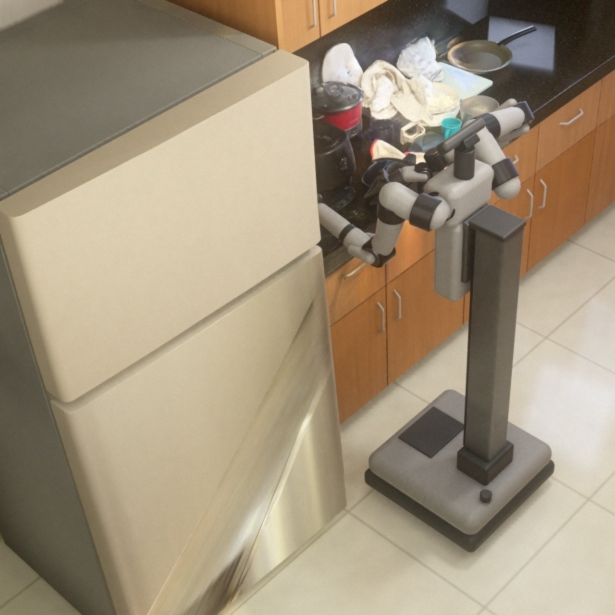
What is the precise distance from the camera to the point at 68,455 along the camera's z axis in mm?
3053

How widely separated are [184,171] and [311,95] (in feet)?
4.952

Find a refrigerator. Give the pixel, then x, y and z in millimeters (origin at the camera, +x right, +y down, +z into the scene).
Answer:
(177, 206), at (-320, -248, 2839)

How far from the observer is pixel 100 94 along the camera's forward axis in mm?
2897

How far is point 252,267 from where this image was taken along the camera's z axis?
3.153 meters

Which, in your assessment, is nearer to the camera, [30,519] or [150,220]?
[150,220]

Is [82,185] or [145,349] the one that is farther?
[145,349]

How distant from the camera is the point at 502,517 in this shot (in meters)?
3.898

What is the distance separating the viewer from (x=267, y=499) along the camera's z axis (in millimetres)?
3660

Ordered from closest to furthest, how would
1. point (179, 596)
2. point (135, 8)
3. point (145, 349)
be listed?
point (145, 349) < point (135, 8) < point (179, 596)

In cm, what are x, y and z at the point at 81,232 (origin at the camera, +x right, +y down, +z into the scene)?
(-52.1, -17.3, 265.7)

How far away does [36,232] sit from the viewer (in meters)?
2.567

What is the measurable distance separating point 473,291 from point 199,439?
0.919 metres

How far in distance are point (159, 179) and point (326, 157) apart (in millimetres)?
1086

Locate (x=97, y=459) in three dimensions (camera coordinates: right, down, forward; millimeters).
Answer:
(-552, 400, 3037)

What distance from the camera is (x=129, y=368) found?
118.75 inches

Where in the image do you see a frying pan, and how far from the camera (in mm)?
[492,51], 4682 mm

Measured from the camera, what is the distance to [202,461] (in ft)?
10.975

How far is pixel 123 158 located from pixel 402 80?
1897 millimetres
